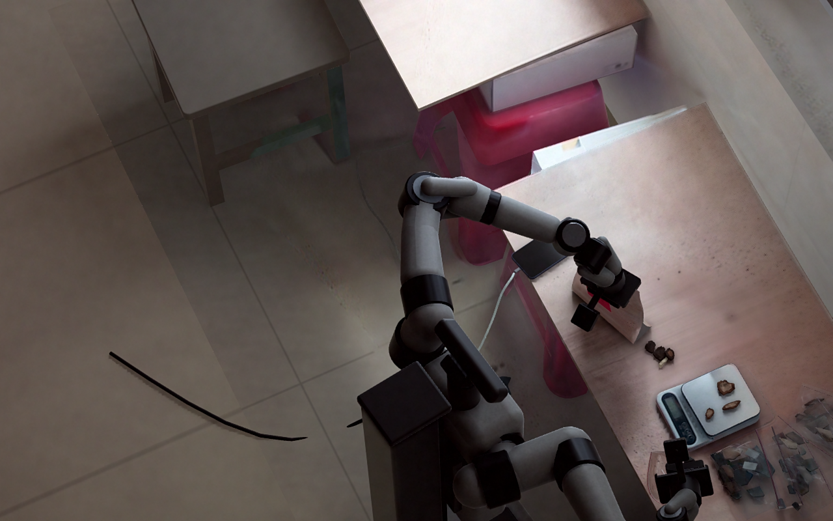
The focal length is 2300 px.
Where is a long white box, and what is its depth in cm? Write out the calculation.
Pixel: (578, 65)
Opposite edges: (485, 103), (637, 44)
Apparent size = √((637 - 485)² + (103 - 44)²) = 163 px
Actual size ≈ 36.3 cm
Distance = focal length · actual size / apparent size = 2300 · 36.3 / 163 = 512.2 cm
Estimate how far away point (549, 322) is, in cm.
516.5
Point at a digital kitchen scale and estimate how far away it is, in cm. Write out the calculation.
Pixel: (696, 396)
Opposite edges: (667, 425), (749, 389)
Apparent size = √((749 - 667)² + (425 - 389)²) = 90 px
Actual size ≈ 18.2 cm
Distance = focal length · actual size / apparent size = 2300 · 18.2 / 90 = 465.1 cm
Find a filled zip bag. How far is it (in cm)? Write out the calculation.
Pixel: (748, 482)
Opposite edges: (734, 442), (763, 512)
Apparent size = √((763 - 734)² + (512 - 442)²) = 76 px
Actual size ≈ 15.2 cm
Distance = focal length · actual size / apparent size = 2300 · 15.2 / 76 = 460.0 cm
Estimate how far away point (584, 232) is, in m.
4.25
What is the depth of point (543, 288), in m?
4.77
